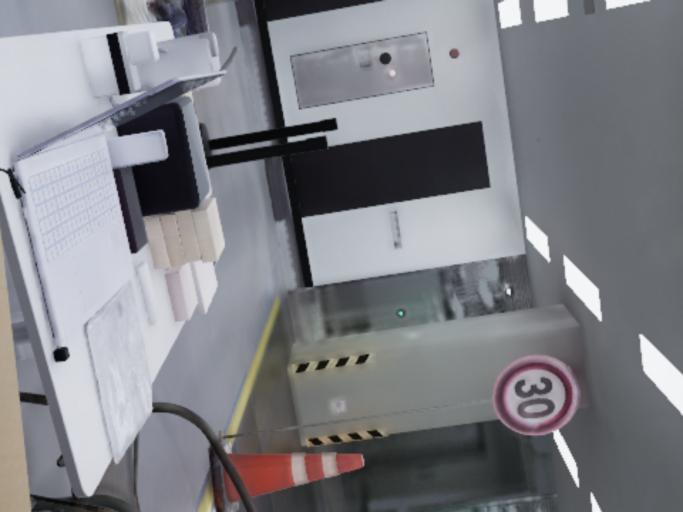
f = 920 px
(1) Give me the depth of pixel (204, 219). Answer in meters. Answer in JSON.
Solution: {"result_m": 1.662}
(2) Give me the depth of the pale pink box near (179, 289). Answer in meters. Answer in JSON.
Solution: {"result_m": 1.759}
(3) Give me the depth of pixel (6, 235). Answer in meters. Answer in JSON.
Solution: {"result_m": 1.076}
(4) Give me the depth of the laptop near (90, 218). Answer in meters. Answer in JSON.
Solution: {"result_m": 1.324}
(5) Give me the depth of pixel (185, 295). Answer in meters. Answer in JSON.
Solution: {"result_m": 1.772}
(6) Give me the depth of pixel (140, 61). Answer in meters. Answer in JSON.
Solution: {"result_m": 1.456}
